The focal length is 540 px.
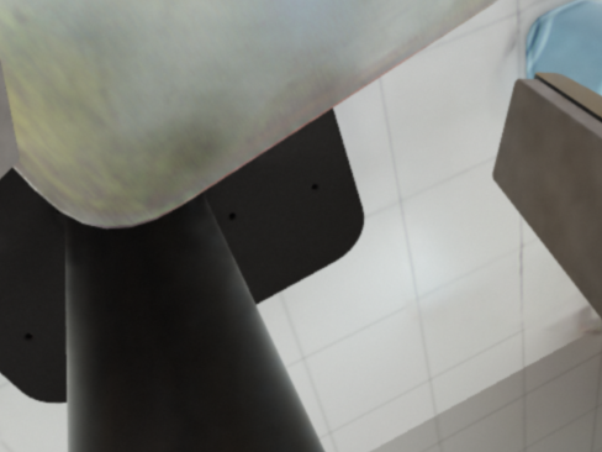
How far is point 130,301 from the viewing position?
0.39 m

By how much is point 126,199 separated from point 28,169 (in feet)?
0.09

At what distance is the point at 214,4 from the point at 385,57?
2.28 inches

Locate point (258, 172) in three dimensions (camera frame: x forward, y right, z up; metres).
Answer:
(0.743, -0.060, 0.075)

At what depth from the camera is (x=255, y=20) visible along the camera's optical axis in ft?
0.48

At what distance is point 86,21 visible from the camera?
13.0cm

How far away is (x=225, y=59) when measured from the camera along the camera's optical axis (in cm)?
14.9

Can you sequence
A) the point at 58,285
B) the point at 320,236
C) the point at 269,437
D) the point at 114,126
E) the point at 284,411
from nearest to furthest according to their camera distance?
the point at 114,126
the point at 269,437
the point at 284,411
the point at 58,285
the point at 320,236

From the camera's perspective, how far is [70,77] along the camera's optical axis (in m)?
0.14

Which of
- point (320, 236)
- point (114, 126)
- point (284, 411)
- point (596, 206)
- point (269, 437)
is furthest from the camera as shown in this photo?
point (320, 236)

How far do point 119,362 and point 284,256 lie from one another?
1.645ft

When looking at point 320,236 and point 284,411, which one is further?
point 320,236

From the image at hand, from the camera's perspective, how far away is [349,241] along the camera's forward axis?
2.867ft

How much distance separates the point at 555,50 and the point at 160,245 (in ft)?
3.85

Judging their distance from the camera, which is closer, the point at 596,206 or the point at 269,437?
the point at 596,206

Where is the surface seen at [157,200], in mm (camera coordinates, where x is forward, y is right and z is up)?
(164, -44, 8)

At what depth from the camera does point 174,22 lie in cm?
13.8

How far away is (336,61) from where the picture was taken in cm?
16.2

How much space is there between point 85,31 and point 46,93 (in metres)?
0.02

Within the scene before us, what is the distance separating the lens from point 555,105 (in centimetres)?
7.1

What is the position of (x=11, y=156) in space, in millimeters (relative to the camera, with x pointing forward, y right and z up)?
(84, -46, 11)

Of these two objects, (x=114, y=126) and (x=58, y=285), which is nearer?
(x=114, y=126)

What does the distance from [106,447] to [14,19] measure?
25.4 cm
